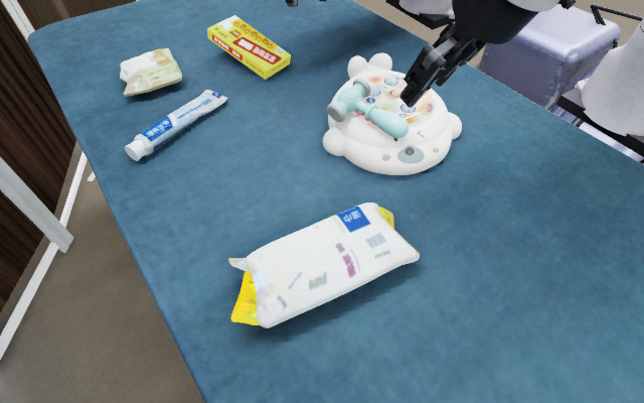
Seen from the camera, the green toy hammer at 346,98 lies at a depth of 0.582 m.
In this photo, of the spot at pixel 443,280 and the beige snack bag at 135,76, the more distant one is the beige snack bag at 135,76.
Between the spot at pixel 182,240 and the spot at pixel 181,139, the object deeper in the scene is the spot at pixel 181,139.
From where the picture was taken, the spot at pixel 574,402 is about 0.392 m away.
